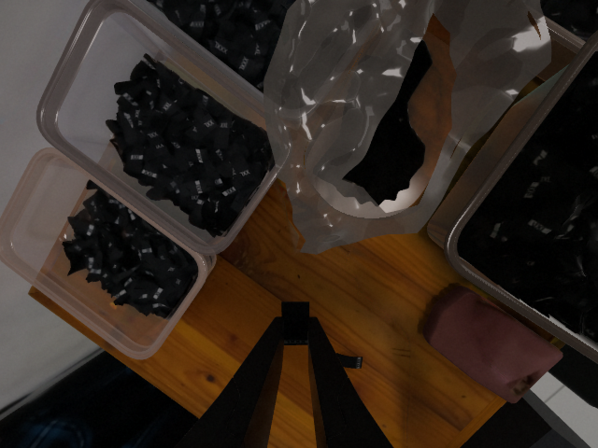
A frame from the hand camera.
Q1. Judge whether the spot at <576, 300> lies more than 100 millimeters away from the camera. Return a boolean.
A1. true

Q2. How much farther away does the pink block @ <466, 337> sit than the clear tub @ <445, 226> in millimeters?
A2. by 33 millimeters

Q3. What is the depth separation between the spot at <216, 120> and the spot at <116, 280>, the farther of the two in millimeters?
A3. About 38 millimeters.

